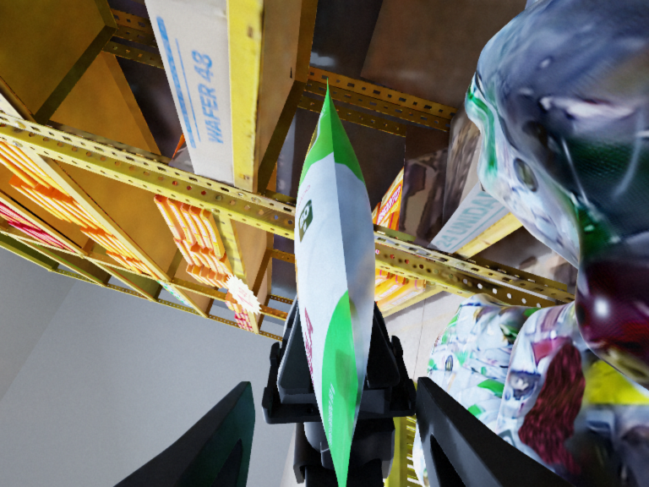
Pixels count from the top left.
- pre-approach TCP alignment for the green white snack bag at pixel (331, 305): 0 cm left, 3 cm up
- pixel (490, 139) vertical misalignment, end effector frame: 6 cm up
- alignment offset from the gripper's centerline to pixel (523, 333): 20 cm right, 13 cm down
